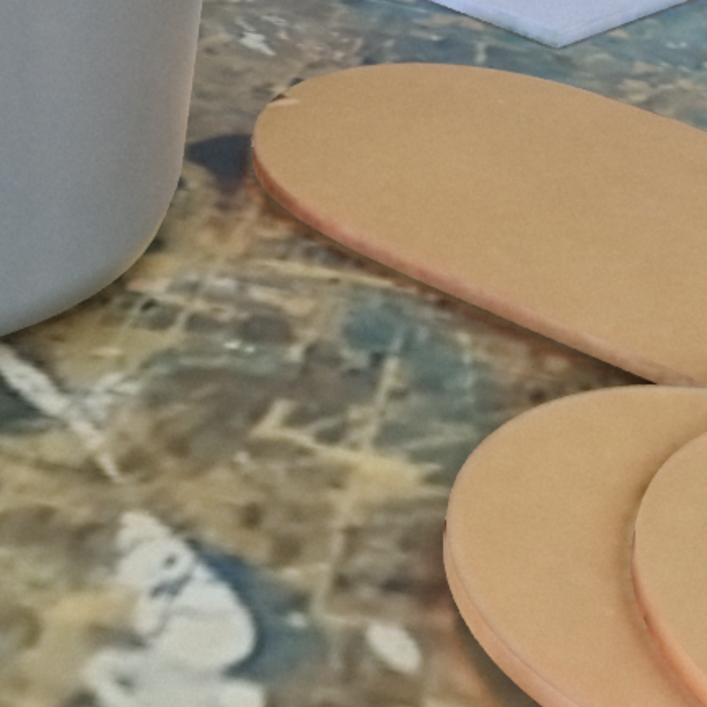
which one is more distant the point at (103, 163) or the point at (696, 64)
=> The point at (696, 64)
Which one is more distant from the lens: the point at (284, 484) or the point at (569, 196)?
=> The point at (569, 196)
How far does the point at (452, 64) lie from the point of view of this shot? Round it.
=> Around 0.29 m
